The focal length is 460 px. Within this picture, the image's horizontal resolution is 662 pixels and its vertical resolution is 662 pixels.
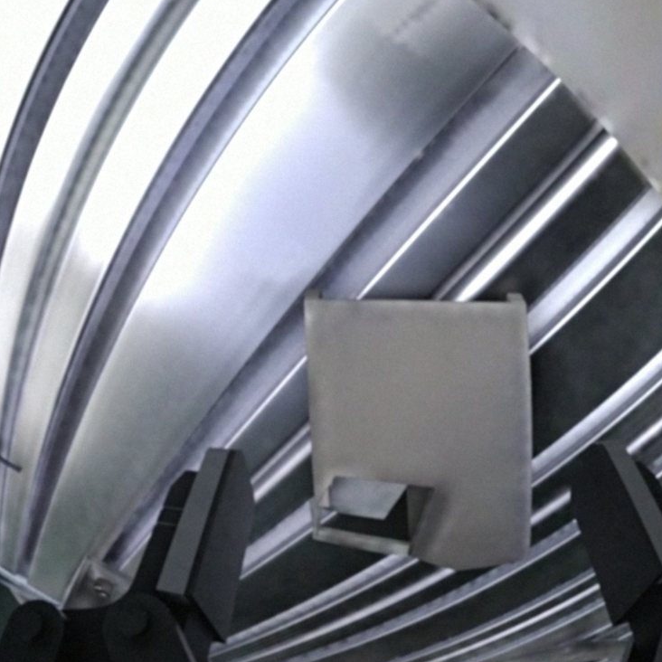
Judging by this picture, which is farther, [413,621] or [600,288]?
[413,621]

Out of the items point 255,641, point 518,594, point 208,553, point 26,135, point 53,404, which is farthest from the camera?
point 255,641

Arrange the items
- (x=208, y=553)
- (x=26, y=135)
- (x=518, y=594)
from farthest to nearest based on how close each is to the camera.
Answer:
(x=518, y=594)
(x=26, y=135)
(x=208, y=553)

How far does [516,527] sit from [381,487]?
3.3cm

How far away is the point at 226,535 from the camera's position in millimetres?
82

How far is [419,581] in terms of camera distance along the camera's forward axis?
0.518 feet

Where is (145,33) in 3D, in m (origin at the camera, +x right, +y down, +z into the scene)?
(-0.038, -0.057, 0.071)

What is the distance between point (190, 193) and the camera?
0.100 m

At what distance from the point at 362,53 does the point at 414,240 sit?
0.038 m

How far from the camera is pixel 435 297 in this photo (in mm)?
96

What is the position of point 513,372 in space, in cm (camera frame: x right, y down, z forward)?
(3.7, 0.9, 8.9)

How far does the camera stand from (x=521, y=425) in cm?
9.0

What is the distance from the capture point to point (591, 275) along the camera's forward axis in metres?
0.098

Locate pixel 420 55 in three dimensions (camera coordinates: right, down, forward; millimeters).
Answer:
(15, -49, 70)

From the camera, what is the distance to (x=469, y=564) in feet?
0.303

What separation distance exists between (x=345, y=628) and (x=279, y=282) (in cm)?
17.8

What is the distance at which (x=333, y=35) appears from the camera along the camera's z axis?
70mm

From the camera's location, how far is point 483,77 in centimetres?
7.1

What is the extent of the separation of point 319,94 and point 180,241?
42 millimetres

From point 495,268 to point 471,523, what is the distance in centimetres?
5.6

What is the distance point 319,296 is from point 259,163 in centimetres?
2.9

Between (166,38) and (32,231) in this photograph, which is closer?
(166,38)

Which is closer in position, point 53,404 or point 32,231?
point 32,231
